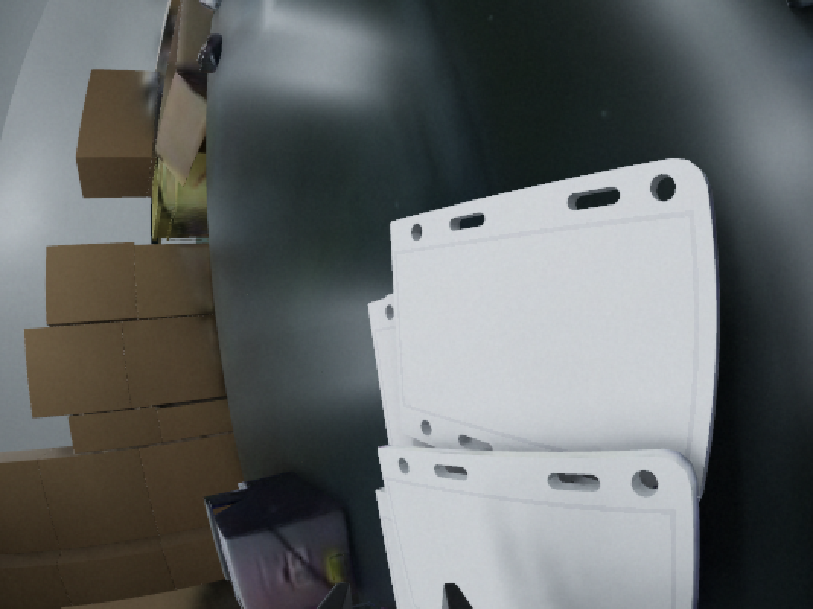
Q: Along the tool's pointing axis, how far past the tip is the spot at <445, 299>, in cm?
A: It's 9.6 cm.
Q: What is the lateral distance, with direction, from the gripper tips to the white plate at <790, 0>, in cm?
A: Something like 15.7 cm to the right.
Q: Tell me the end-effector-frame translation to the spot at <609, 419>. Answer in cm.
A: In the end effector's own frame, reaching the spot at <609, 419> takes a move of 6.5 cm to the right, 3.6 cm up and 3.2 cm forward.
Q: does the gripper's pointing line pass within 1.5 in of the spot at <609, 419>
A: Nope.
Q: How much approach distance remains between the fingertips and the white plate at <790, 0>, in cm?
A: 3.3 cm.
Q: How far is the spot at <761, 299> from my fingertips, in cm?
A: Estimated at 17.0 cm.
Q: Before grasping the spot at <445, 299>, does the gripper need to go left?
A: Nope.
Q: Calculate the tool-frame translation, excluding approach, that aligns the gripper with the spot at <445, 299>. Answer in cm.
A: Go 1.9 cm to the right and 6.2 cm up.
